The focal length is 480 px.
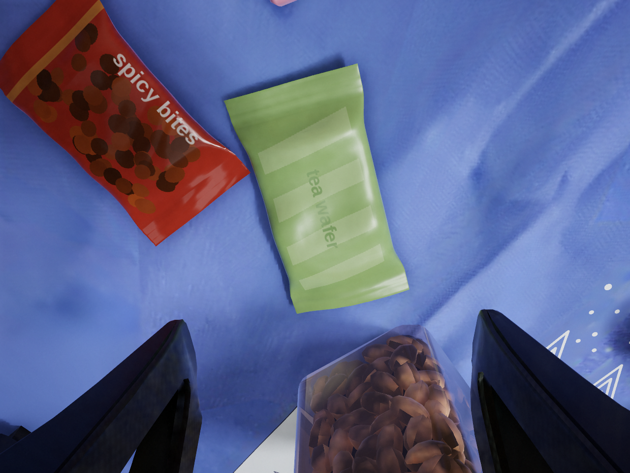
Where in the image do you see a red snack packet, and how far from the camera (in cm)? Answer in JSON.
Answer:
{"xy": [76, 104], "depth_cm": 18.3}

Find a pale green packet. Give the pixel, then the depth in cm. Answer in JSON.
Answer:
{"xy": [286, 127], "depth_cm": 19.0}

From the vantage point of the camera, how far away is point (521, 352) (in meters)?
0.081

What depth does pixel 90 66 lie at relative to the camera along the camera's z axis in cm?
17.6

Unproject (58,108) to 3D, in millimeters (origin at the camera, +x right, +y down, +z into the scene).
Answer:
(-98, -49, 184)

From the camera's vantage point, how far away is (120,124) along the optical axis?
186mm

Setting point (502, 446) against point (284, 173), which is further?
point (284, 173)

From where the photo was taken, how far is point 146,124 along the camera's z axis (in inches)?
7.31

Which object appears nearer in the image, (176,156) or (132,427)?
(132,427)

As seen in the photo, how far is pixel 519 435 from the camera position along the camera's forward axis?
88mm

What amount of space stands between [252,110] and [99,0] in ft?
0.215

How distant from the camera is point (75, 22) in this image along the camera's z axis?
6.97 inches

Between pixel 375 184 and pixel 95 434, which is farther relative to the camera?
pixel 375 184

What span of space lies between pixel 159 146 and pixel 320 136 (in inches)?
2.47

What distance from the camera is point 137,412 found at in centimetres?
7.4

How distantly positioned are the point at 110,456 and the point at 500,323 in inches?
2.74

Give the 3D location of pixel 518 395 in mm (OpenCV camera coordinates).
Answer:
(32, 25, 76)

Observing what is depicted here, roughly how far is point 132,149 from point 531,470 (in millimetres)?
170
